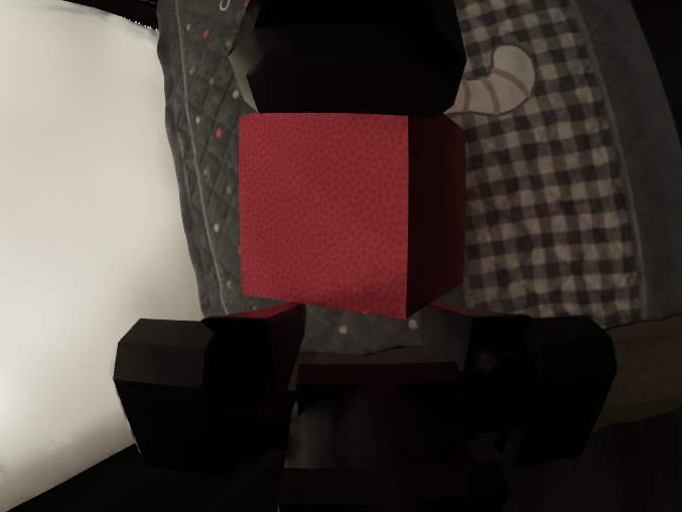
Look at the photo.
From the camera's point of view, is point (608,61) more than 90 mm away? Yes
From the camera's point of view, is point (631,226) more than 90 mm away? Yes
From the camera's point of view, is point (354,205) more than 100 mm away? Yes
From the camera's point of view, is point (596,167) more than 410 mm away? No
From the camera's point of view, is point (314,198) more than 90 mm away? Yes
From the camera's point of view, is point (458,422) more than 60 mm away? Yes
